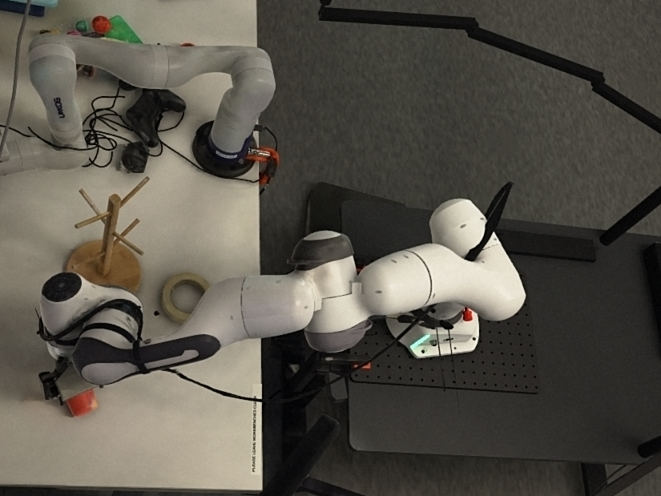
camera to the spot at (373, 284) distance pls
Report lengths in m. Digits only. -> 1.59
Say whether the spot at (297, 404) is located less than 6m from the camera that shot this. Yes or no? -> yes
How far does the camera sit from the wooden mug tree at (116, 269) (m)? Digits only. -> 2.00
